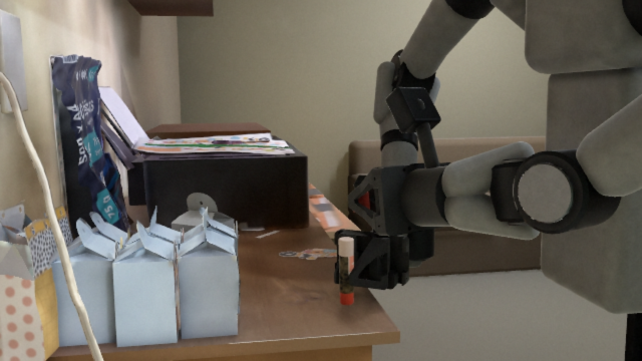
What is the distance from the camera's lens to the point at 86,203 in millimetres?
1024

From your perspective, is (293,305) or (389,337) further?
(293,305)

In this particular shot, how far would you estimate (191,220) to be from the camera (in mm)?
831

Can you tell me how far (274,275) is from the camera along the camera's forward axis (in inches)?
35.40

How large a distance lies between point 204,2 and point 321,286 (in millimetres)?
1328

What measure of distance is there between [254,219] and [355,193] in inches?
22.68

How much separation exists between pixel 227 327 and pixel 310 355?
0.103 metres

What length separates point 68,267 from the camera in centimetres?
53.6

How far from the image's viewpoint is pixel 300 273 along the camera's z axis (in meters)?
0.908

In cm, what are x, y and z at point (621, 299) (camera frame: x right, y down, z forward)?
(33.8, 13.4, 67.7)

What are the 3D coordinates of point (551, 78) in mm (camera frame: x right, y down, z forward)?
(299, -132, 783)

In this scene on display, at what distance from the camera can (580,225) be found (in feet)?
1.478

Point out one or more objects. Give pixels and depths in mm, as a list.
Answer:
- finished gift box (134,324): 642 mm
- printed sheet (223,149): 1214 mm
- power cord (16,107): 527 mm
- white paper (106,95): 1322 mm

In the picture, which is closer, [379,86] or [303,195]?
[379,86]

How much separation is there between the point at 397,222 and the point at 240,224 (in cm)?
66.6

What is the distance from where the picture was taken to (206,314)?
66.2 cm

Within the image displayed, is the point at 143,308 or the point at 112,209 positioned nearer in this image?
the point at 143,308

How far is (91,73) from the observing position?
1.163 m
